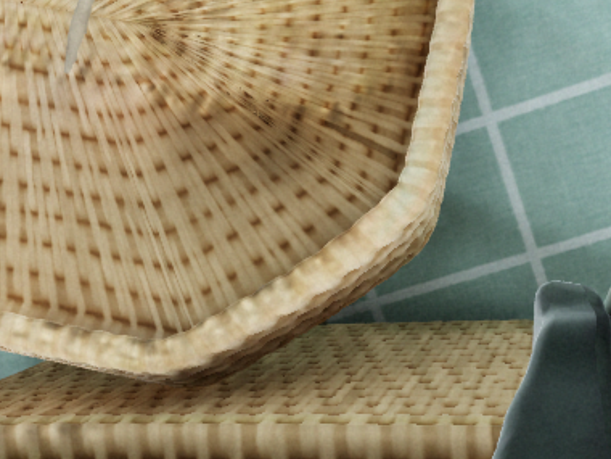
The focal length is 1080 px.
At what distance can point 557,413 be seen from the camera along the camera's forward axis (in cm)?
8.8

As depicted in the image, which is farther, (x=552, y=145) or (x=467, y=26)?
(x=552, y=145)

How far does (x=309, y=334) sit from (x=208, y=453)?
9.0cm

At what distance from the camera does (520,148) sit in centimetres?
28.8

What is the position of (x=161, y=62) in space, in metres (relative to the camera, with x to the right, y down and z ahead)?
(-0.034, -0.039, 0.261)

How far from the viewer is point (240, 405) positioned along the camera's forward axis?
21.5cm

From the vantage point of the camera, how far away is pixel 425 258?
299 millimetres

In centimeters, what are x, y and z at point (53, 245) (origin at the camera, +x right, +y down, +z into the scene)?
(-5.7, 0.4, 25.0)

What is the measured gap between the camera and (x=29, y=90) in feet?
0.868

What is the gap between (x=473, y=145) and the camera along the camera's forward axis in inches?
11.48

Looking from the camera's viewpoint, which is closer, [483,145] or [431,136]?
[431,136]

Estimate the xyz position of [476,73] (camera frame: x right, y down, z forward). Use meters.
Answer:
(0.046, -0.042, 0.289)

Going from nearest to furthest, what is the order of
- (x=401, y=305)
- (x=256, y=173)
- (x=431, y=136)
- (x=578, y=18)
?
(x=431, y=136), (x=256, y=173), (x=578, y=18), (x=401, y=305)

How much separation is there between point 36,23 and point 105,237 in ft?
0.196

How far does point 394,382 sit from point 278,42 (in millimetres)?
87

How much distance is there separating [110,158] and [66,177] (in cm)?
1.1

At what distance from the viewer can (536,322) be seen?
0.380ft

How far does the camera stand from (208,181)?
249 millimetres

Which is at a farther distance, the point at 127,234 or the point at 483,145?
the point at 483,145

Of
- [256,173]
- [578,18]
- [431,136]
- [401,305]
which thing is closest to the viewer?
[431,136]

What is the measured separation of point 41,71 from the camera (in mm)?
267

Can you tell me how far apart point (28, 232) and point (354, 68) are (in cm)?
8.4

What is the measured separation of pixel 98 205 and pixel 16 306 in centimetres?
2.9
